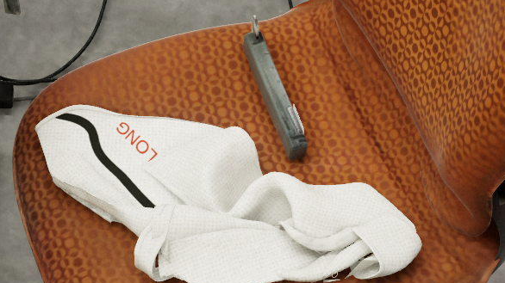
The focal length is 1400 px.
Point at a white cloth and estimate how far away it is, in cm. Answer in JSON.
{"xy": [210, 189], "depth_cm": 168.8}
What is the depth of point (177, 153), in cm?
174.1
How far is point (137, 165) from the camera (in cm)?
173.9
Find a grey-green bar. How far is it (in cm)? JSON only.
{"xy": [256, 49], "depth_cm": 181.4}
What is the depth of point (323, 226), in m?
1.664
